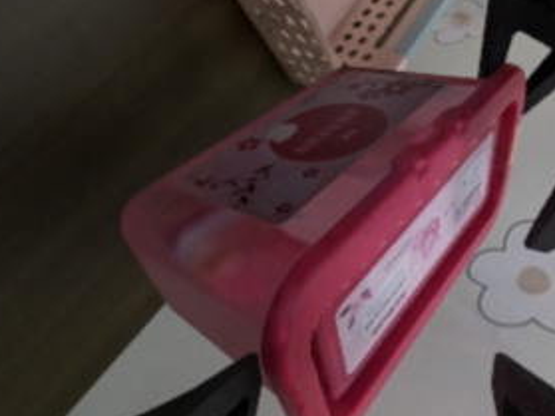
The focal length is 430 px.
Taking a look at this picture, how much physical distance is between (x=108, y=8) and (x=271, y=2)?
0.093 metres

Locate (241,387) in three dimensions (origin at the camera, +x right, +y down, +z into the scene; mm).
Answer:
(-9, 54, 131)

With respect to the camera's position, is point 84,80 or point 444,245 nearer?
point 444,245

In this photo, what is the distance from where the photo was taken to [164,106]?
0.332 metres

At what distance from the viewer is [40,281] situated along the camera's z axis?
320 millimetres

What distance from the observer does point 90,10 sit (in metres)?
0.288

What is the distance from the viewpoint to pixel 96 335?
0.357m

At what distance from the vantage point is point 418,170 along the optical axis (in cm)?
13.8

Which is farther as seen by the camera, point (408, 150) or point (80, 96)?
point (80, 96)

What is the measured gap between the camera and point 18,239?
0.304 metres

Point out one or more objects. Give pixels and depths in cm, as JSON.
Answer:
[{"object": "red plastic lidded box", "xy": [323, 261], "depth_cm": 11.3}]

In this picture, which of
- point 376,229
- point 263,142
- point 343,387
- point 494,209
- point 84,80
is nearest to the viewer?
point 376,229

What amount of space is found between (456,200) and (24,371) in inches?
12.17

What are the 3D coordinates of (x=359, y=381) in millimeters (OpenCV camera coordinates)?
(36, 73, 172)

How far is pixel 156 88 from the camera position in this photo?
1.065ft

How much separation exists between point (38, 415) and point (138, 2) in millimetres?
291

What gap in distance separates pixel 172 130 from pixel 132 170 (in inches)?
1.54

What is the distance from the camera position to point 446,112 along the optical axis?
0.515 ft
